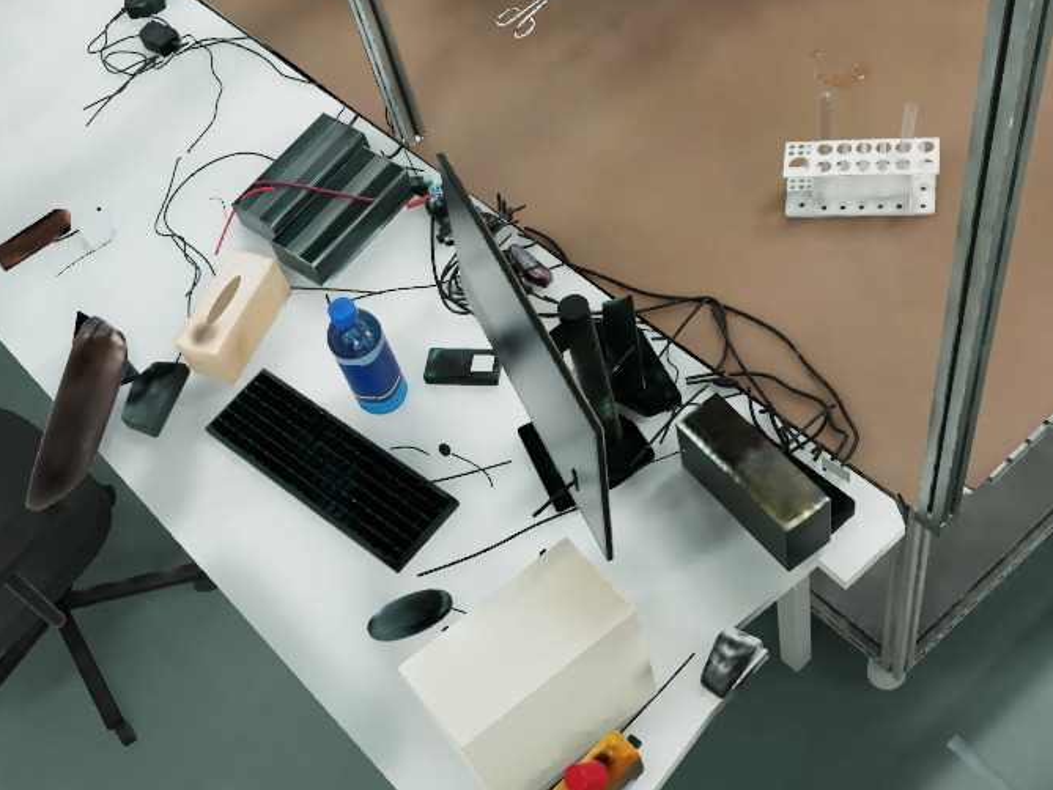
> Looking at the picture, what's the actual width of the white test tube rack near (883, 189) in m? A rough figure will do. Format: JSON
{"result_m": 0.1}
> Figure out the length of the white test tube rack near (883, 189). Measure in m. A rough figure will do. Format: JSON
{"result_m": 0.2}
